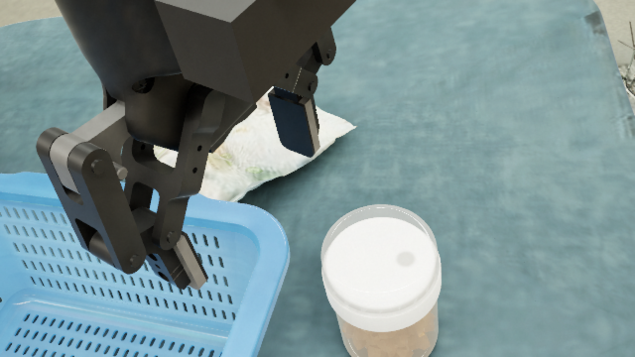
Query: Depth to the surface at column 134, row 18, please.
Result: Around 198 mm.
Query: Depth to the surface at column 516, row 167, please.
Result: Around 512 mm.
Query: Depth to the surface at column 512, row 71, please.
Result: Around 586 mm.
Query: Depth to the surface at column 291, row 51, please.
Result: Around 172 mm.
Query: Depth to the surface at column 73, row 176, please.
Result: Around 218 mm.
